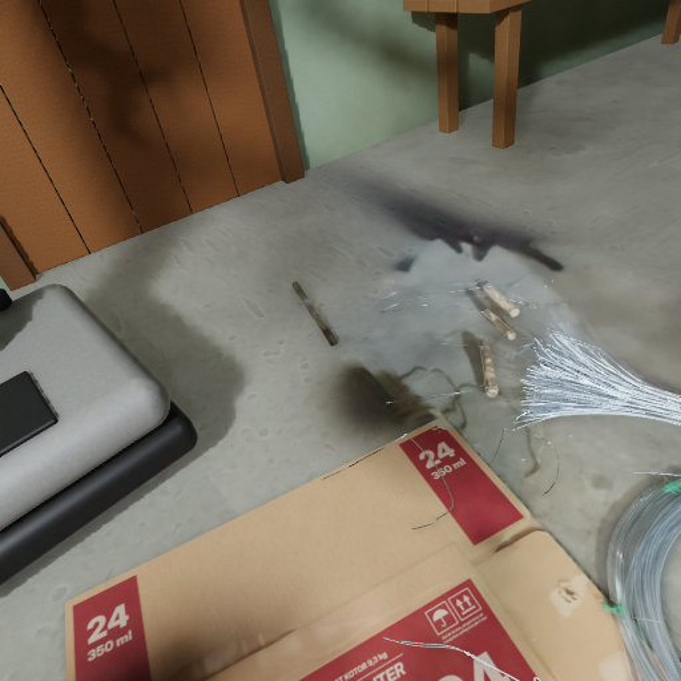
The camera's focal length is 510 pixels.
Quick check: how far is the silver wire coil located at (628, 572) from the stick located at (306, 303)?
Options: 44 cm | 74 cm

74 cm

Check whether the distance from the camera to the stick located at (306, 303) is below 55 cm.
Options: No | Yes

No

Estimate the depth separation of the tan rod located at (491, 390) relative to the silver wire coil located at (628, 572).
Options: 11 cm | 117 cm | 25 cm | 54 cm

25 cm

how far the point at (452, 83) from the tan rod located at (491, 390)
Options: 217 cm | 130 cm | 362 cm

130 cm

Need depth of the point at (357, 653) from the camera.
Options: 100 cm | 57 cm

57 cm

